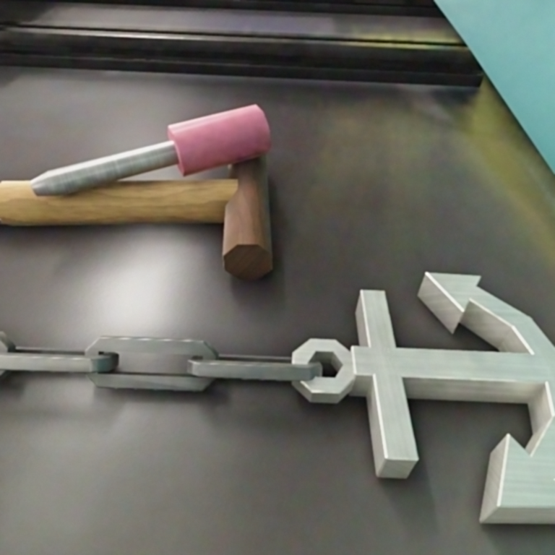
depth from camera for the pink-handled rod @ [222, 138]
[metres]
It's about 0.143 m away.
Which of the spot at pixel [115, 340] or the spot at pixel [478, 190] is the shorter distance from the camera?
It's the spot at pixel [115, 340].
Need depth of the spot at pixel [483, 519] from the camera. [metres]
Maybe 0.084 m.
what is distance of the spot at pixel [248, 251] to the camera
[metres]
I'd say 0.125 m.
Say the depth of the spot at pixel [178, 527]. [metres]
Depth: 0.084 m.
